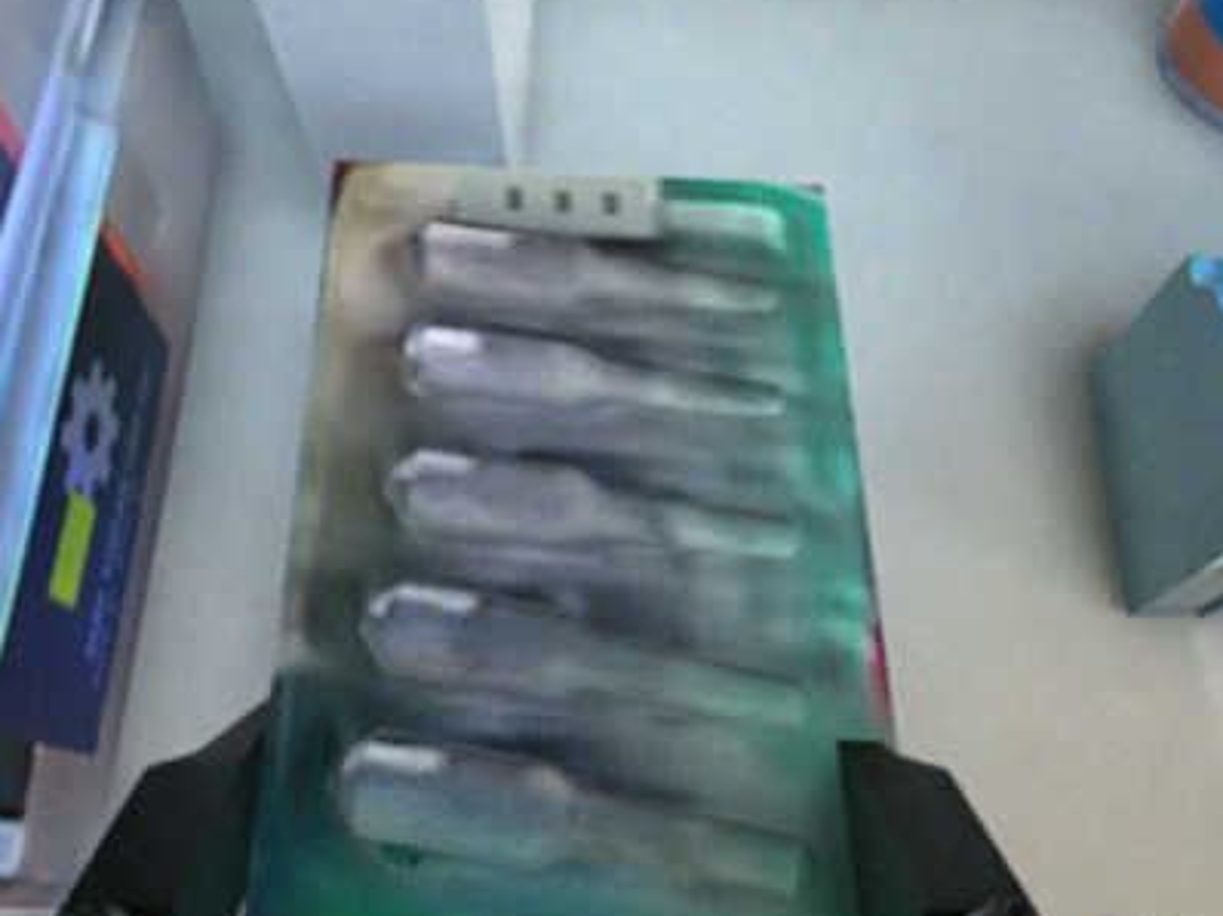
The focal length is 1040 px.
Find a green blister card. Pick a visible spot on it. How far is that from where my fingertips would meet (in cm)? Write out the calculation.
Where the fingertips would meet: pixel (544, 678), depth: about 18.3 cm
Green blister card: pixel (588, 416), depth: about 17.8 cm
Forward = object depth - fingertip depth = 17.8 - 18.3 = -0.5 cm
Right of the fingertips: about 0.7 cm
Down from the fingertips: about -4.6 cm
Total distance = sqrt(forward^2 + right^2 + down^2) = sqrt((-0.5)^2 + 0.7^2 + (-4.6)^2) = 4.7 cm
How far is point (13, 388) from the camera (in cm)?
19.9
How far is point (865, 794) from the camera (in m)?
0.137
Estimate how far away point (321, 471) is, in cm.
17.5
